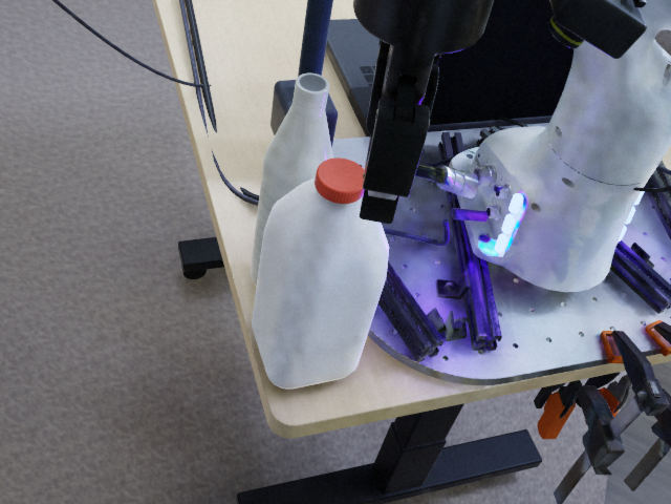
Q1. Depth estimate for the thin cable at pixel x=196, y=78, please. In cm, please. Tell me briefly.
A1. Depth: 101.6 cm.

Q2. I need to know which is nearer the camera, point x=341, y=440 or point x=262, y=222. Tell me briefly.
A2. It looks like point x=262, y=222 is nearer.

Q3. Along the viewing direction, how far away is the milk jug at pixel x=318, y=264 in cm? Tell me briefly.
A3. Maybe 60.1 cm.

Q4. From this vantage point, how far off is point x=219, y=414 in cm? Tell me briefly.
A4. Close to 152.3 cm.

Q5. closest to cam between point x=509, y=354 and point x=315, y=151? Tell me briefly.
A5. Looks like point x=315, y=151.

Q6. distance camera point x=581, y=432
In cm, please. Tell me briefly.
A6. That's 162.9 cm.

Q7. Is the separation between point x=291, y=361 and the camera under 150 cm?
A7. Yep.

